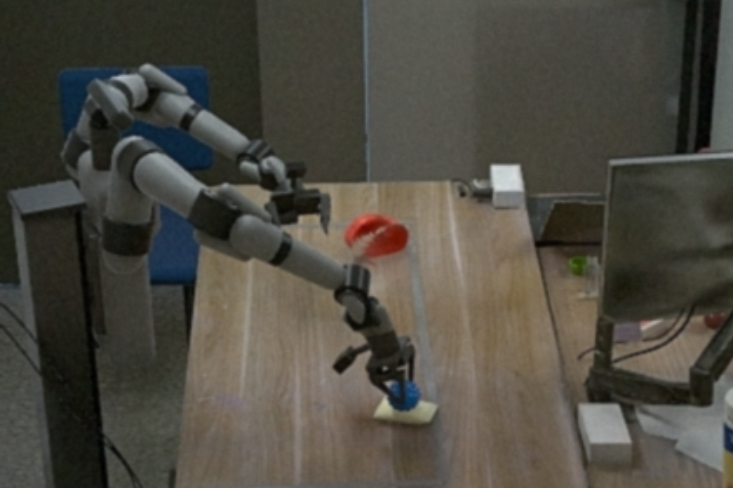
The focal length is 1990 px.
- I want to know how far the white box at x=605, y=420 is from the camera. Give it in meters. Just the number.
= 3.74
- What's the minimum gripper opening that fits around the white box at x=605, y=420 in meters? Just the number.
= 0.09
